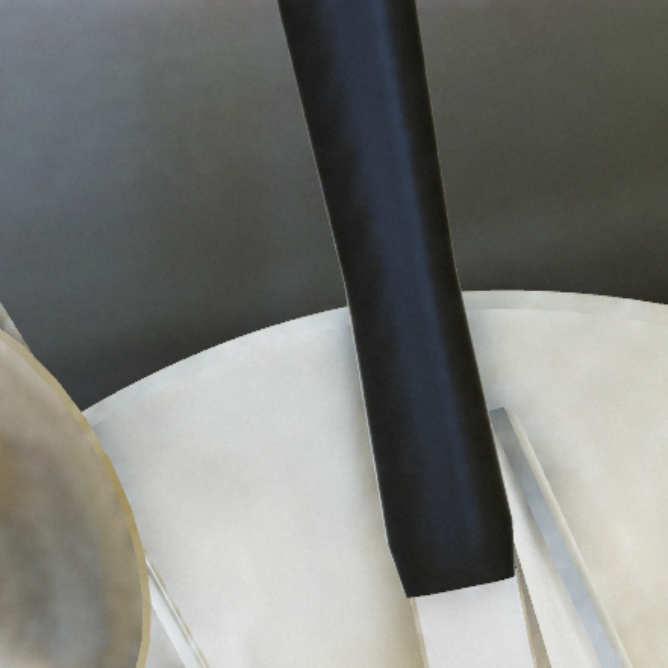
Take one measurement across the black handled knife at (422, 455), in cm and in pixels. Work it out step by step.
Actual span ≈ 1.5 cm
Endpoints: (374, 466), (495, 441)
Span in pixels = sqrt((495 - 374)^2 + (466 - 441)^2) = 124 px
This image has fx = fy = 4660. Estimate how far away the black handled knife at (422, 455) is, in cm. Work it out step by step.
Depth = focal length * actual span / span in pixels = 4660 * 1.5 / 124 = 56.4 cm
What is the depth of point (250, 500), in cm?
60.0
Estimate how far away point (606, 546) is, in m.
0.613
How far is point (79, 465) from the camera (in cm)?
57.6
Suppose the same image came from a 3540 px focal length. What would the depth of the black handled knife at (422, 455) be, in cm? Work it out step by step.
Depth = focal length * actual span / span in pixels = 3540 * 1.5 / 124 = 42.8 cm
